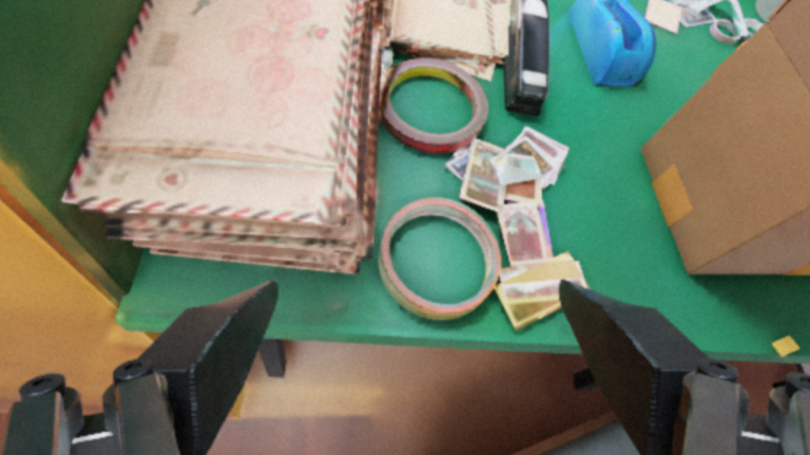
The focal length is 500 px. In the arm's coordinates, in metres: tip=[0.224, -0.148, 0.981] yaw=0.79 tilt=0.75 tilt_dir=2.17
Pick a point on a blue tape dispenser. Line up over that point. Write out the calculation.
Blue tape dispenser: pixel (618, 55)
Going straight down, the gripper lands at: (327, 448)
Error right in the image ≈ 0.223 m
Error up in the image ≈ 0.285 m
Image right, in the arm's axes = (cos(yaw), sin(yaw)) = (cos(0.79), sin(0.79)) = (0.704, 0.710)
Image up, in the arm's axes = (-sin(yaw), cos(yaw)) = (-0.710, 0.704)
Move = error right × image right + error up × image up = 0.223 × (0.704, 0.710) + 0.285 × (-0.710, 0.704) = (-0.045, 0.359) m
New position = tip + move = (0.224, -0.148) + (-0.045, 0.359) = (0.179, 0.211) m
Distance to move = √((-0.045)² + 0.359²) = 0.362 m
Lined up to begin with (within 0.02 m)? 0.362 ≥ 0.02, so no
